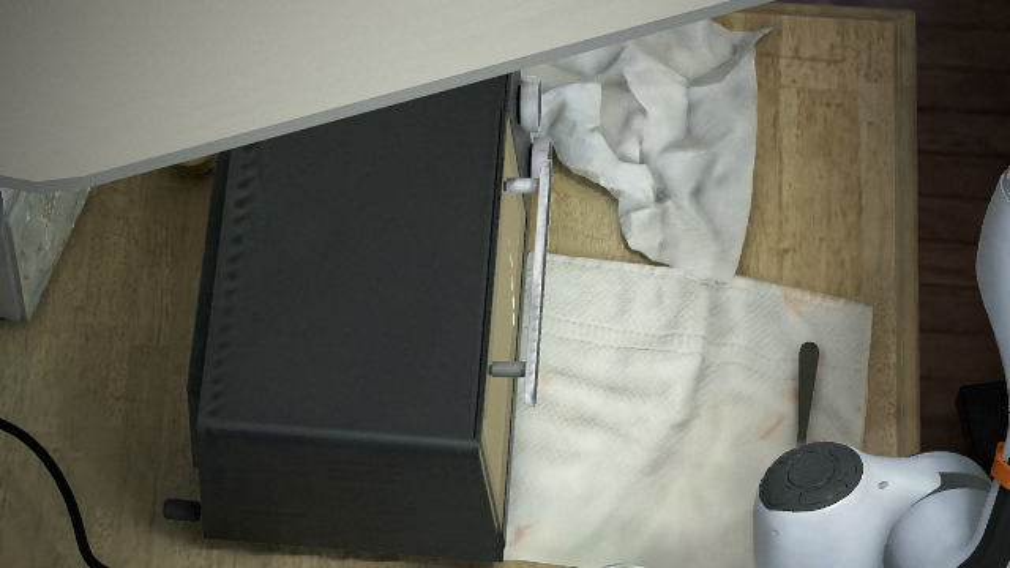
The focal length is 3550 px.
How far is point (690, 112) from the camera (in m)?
2.879
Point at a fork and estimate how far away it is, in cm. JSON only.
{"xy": [810, 357], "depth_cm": 278.9}
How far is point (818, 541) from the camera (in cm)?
234.1
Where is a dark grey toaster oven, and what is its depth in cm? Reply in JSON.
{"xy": [366, 291], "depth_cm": 257.6}
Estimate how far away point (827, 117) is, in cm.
290.7
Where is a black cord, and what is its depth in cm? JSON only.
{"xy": [14, 431], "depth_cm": 265.0}
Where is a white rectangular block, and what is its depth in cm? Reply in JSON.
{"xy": [30, 231], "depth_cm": 271.5}
